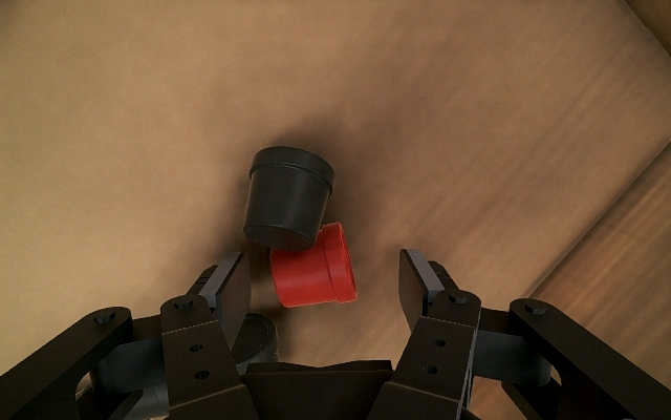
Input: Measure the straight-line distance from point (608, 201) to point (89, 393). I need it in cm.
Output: 21.0
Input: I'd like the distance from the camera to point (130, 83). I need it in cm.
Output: 13.8
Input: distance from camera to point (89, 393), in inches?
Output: 4.0
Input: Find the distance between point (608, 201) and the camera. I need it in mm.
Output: 180
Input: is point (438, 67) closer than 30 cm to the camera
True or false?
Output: true
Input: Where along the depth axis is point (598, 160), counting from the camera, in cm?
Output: 17.4
